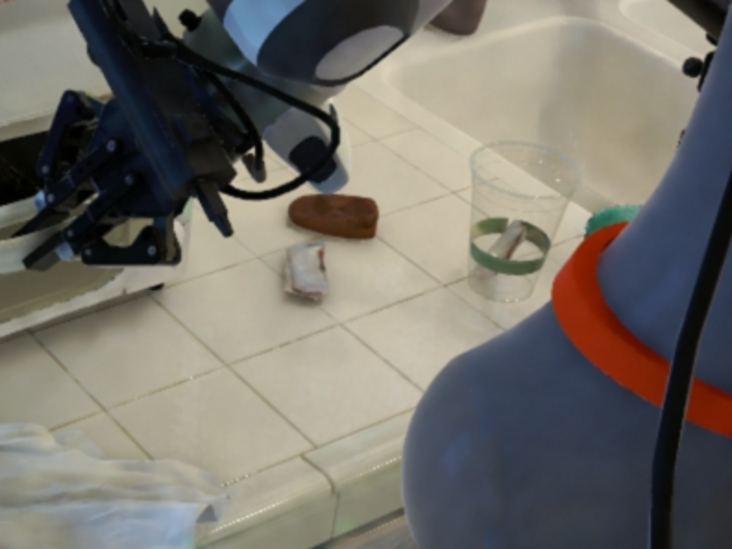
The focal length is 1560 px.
What would you say the width of the clear plastic cup is? I need it in cm. Answer in a sentence.
=> The physical width of the clear plastic cup comes out to 7 cm.
Determine the length of the clear plastic cup. I need it in cm. Answer in a sentence.
=> The span of the clear plastic cup along its longest direction is 13 cm.
Quick one: the clear plastic cup or the crumpled white towel at (45, 488), which is farther out from the camera? Answer in a sentence.
=> In this photo, of the crumpled white towel at (45, 488) and the clear plastic cup, the more distant one is the clear plastic cup.
